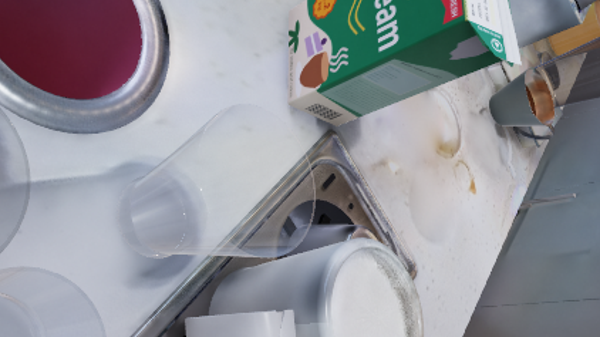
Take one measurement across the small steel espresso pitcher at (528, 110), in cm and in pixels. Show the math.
True size ≈ 7.0 cm
Opposite edges: (508, 126), (551, 94)
Apparent size = √((551 − 508)² + (126 − 94)²) = 54 px
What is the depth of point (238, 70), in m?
0.448
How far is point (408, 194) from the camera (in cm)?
56.0
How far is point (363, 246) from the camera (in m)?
0.327
